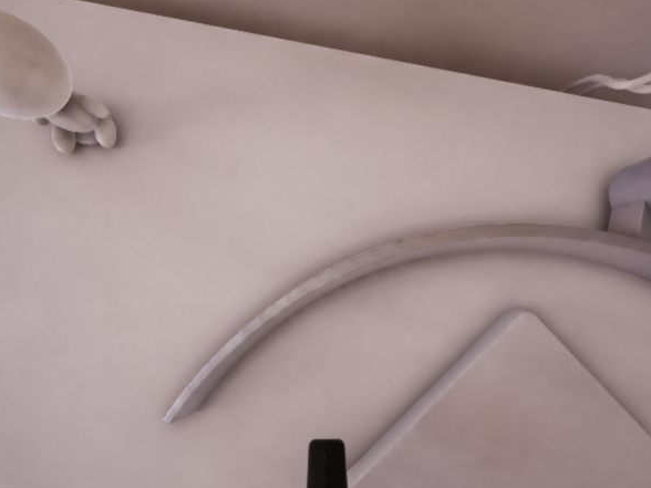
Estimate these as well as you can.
checking depth order, pixel (x=533, y=398) or pixel (x=176, y=84) nearer the camera? Format: JSON -> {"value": "pixel (x=533, y=398)"}
does pixel (x=438, y=190) sit further than 6.8 cm away from the lens
Format: JSON -> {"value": true}
Tell me how far it is between pixel (x=533, y=398) and pixel (x=624, y=116). I need it in cm. Format: JSON -> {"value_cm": 17.8}
Quick one: depth of pixel (x=282, y=289)? I need it in cm. Format: JSON -> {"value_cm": 14.0}
Camera distance of pixel (x=341, y=294)? I need it in cm. Format: JSON -> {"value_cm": 14.0}
Pixel (x=32, y=367) and pixel (x=624, y=116): which is further from the camera? Format: JSON -> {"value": "pixel (x=624, y=116)"}
